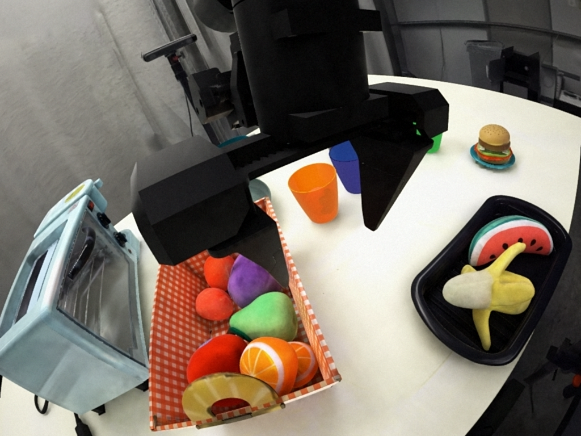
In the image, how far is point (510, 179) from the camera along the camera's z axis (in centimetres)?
35.5

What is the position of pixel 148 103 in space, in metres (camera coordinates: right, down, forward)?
(-0.658, -0.532, 1.018)

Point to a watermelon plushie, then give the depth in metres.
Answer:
[537, 242], 0.229 metres

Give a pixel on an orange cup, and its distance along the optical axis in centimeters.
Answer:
(313, 175), 44.2 centimeters

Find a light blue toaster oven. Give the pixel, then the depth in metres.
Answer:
[44,334], 0.173 metres

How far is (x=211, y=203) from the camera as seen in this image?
84 mm

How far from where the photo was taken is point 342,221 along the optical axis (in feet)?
1.40

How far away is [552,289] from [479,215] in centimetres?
14.8

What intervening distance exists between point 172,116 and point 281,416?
1.25 metres

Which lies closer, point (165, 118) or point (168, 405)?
point (168, 405)

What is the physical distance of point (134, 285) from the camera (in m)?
0.41

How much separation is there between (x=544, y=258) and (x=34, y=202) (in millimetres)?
1642

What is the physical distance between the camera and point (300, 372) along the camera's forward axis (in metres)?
0.22

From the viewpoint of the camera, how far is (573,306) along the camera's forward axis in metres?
0.63

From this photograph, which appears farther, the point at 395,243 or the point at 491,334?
the point at 395,243

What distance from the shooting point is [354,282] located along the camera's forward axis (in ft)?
1.10

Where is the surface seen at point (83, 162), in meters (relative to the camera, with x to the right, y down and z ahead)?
(-0.940, -0.253, 0.918)

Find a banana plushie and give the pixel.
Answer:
[492,296]

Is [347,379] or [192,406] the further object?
[347,379]

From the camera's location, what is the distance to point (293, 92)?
0.10 m

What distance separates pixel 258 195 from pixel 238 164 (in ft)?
1.46

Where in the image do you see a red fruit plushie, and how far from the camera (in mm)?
[207,306], 319 mm
